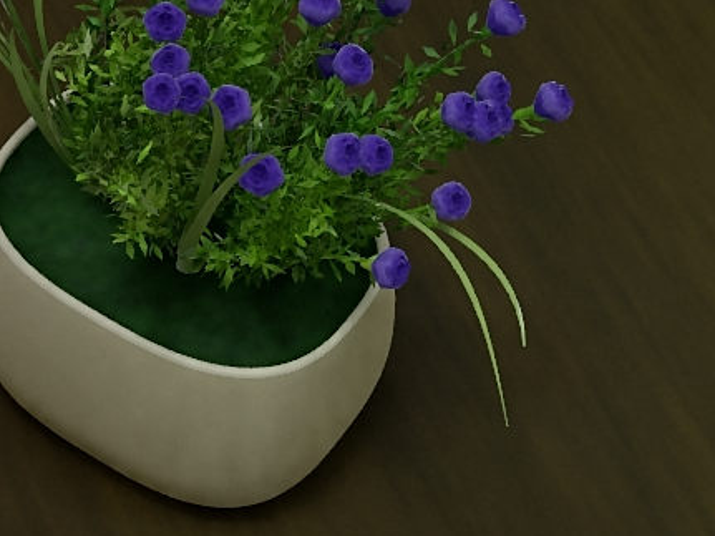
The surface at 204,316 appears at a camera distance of 23.9 in.
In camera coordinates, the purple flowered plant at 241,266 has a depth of 23.3 in.
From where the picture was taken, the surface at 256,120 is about 22.1 in away.
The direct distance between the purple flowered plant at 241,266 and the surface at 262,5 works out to 2.6 in.
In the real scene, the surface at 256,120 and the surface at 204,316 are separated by 2.6 in, point to point.
